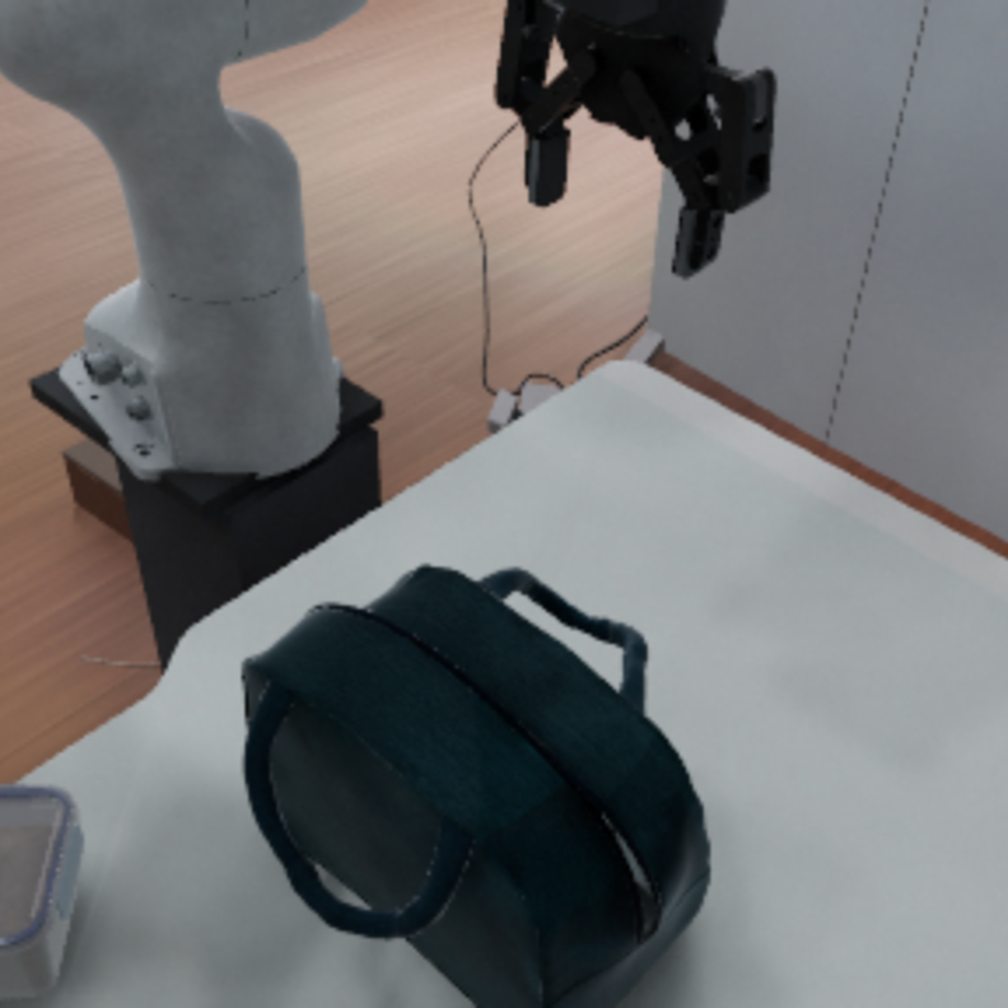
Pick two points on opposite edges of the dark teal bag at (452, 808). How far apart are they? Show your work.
True span ≈ 18.4 cm
Endpoints: (284, 867), (664, 734)
Span in pixels = √((664 − 284)² + (867 − 734)²) = 403 px
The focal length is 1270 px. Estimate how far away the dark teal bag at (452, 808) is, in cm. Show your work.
Distance = focal length × true span ÷ span in pixels = 1270 × 18.4 ÷ 403 = 58.0 cm
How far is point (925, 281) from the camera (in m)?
1.91
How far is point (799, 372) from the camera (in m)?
2.15
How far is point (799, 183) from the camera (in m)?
1.97
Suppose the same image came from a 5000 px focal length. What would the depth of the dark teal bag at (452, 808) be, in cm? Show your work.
Distance = focal length × true span ÷ span in pixels = 5000 × 18.4 ÷ 403 = 228.3 cm
